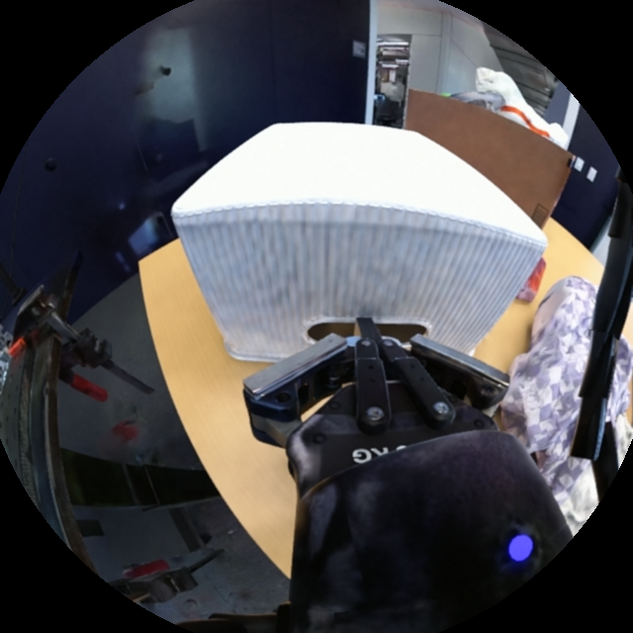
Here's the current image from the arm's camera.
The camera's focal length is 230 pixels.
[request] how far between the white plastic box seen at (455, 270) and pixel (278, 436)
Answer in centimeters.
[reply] About 13.9cm apart.
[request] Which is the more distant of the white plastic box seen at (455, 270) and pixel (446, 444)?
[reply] The white plastic box seen at (455, 270) is the more distant one.
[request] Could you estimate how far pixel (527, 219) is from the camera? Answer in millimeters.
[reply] That's 121mm.
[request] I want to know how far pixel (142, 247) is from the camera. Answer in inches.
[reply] The camera is 53.2in from pixel (142, 247).
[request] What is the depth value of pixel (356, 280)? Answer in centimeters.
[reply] Estimated at 14.4cm.
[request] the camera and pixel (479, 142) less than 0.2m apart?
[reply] No
